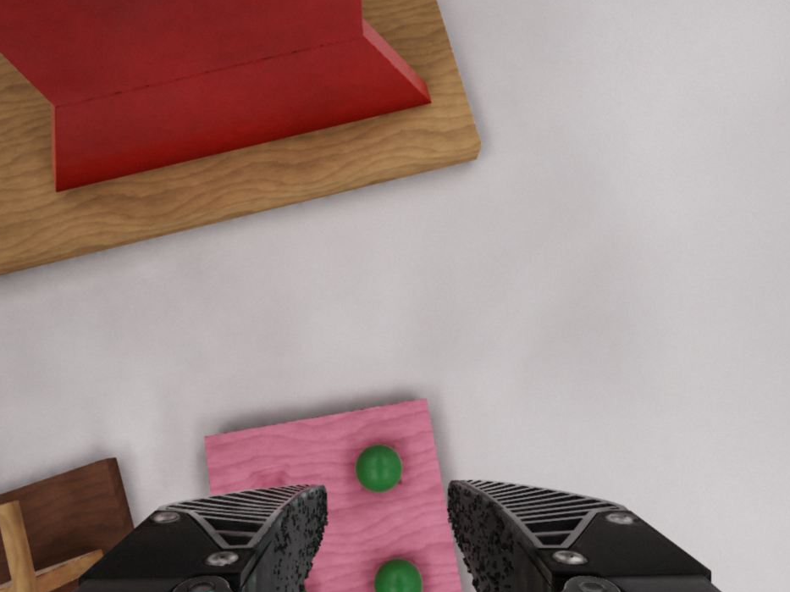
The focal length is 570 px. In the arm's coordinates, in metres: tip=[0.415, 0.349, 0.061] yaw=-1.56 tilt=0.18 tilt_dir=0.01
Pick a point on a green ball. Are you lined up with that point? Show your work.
Green ball: at (385, 469)
Where the gripper would land: (385, 486)
Error right in the image ≈ 0.000 m
Error up in the image ≈ 0.006 m
Image right, in the arm's axes = (cos(yaw), sin(yaw)) = (cos(-1.56), sin(-1.56)) = (0.011, -1.000)
Image up, in the arm's axes = (-sin(yaw), cos(yaw)) = (1.000, 0.011)
Move = error right × image right + error up × image up = 0.000 × (0.011, -1.000) + 0.006 × (1.000, 0.011) = (0.006, 0.000) m
New position = tip + move = (0.415, 0.349) + (0.006, 0.000) = (0.421, 0.349) m
Length of the move = √(0.006² + 0.000²) = 0.006 m
Lined up (within 0.02 m)? 0.006 < 0.02, so yes
